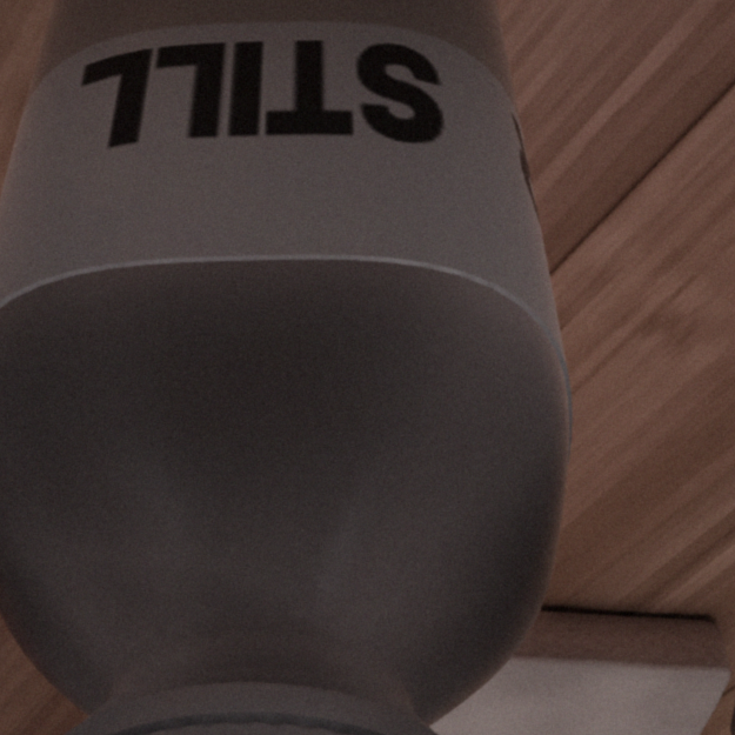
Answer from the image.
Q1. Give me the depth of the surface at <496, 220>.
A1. 12.5 cm.

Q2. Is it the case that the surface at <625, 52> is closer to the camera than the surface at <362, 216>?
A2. No.

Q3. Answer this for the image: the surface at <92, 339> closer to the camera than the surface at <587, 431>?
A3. Yes.

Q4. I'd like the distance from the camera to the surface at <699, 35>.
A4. 28.3 cm.

